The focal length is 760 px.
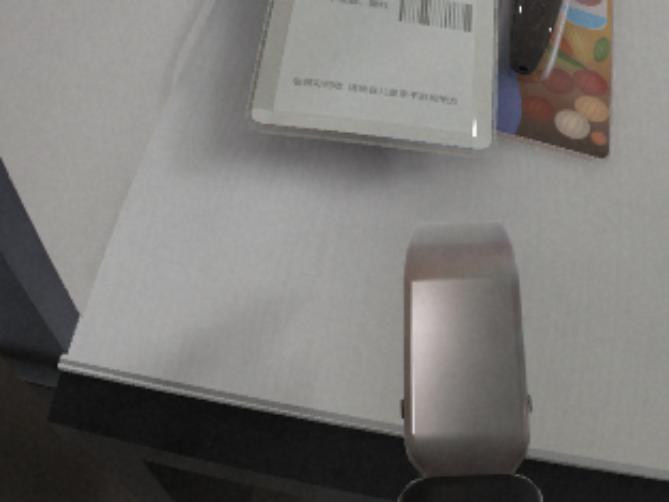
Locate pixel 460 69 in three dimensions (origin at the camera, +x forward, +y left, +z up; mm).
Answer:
(228, -37, 56)

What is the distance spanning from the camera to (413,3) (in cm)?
23.8

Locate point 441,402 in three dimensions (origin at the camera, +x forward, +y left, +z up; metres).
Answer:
(0.119, -0.017, -0.024)

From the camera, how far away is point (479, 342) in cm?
12.3

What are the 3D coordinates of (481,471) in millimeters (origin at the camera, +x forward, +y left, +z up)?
(113, -23, -34)

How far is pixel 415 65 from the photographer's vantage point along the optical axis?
228 millimetres

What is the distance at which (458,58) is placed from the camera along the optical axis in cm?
23.0

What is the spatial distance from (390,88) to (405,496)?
142 millimetres

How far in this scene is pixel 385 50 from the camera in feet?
0.75

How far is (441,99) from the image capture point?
22.3cm

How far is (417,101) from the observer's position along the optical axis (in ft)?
0.73

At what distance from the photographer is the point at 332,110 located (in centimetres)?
21.9

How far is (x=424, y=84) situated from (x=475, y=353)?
0.402 ft

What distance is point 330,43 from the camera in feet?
0.75
